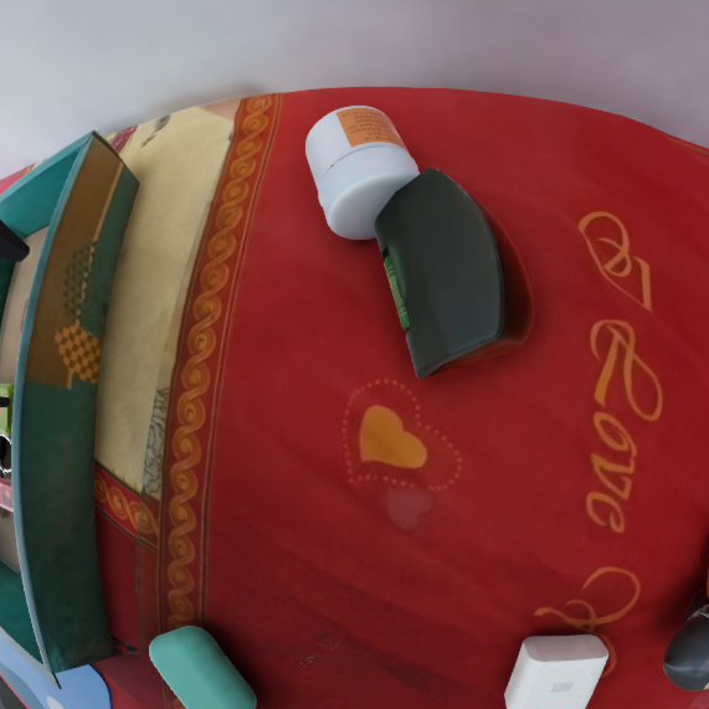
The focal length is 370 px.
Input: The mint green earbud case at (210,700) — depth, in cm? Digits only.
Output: 11.2
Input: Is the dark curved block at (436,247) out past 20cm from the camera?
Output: no
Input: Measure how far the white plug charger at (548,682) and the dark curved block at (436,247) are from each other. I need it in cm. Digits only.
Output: 16.3
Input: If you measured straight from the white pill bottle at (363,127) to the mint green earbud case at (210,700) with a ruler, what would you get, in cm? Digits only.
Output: 25.8
